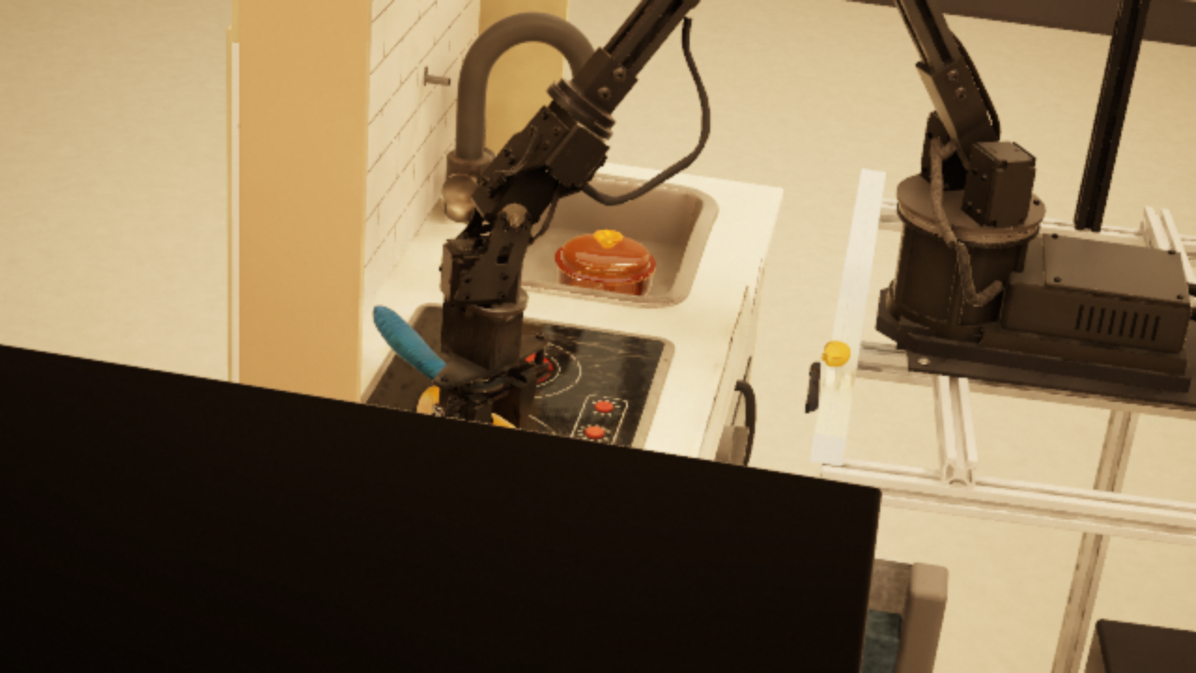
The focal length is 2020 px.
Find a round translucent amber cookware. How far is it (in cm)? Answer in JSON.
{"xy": [619, 266], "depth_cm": 166.2}
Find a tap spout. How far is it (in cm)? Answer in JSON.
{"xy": [466, 122], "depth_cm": 161.5}
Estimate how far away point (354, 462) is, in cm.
88.0
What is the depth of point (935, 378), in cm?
135.6
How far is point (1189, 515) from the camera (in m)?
1.237
